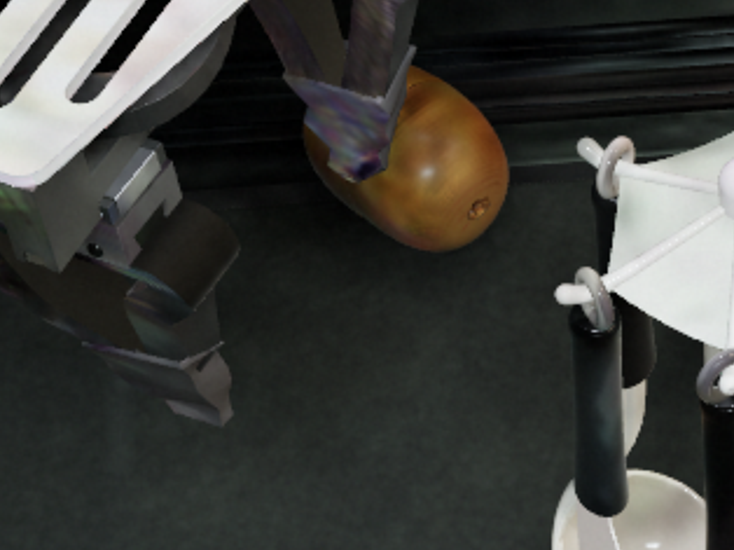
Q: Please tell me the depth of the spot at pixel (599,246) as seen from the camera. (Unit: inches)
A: 29.3 in
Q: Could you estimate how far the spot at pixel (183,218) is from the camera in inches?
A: 25.9 in
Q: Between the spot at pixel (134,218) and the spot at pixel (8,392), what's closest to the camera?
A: The spot at pixel (134,218)
